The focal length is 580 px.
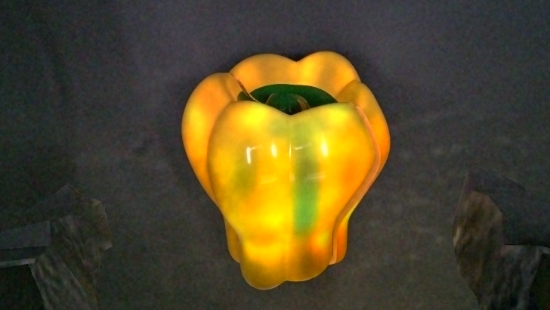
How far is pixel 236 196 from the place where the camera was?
133 mm

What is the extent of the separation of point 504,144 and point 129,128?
0.375 feet

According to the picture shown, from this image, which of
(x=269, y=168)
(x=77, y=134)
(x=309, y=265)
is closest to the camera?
(x=269, y=168)

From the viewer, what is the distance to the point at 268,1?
16.4cm

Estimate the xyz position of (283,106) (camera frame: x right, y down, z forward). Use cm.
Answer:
(0.2, -1.2, 14.3)

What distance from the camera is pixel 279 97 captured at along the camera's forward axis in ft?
0.474

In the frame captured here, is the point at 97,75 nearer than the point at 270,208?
No

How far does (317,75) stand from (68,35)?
7.6cm

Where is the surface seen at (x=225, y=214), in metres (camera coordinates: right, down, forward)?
(-0.012, 0.014, 0.140)

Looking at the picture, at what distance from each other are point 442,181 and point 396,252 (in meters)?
0.028

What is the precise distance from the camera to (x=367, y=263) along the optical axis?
0.188 metres

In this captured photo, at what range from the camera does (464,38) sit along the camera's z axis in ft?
0.538

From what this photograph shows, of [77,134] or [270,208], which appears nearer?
[270,208]

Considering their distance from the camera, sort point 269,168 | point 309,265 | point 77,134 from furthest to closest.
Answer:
point 77,134
point 309,265
point 269,168

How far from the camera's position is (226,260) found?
19.1cm

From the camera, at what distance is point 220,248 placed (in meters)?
0.189

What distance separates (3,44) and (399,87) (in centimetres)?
11.9

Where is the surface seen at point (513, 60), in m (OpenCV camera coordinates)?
(0.068, -0.027, 0.165)

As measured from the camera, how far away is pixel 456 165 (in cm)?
17.6

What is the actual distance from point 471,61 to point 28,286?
0.131m

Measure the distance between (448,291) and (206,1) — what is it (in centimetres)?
12.0

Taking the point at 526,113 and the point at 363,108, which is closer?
the point at 363,108

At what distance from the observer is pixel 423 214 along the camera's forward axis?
7.13 inches
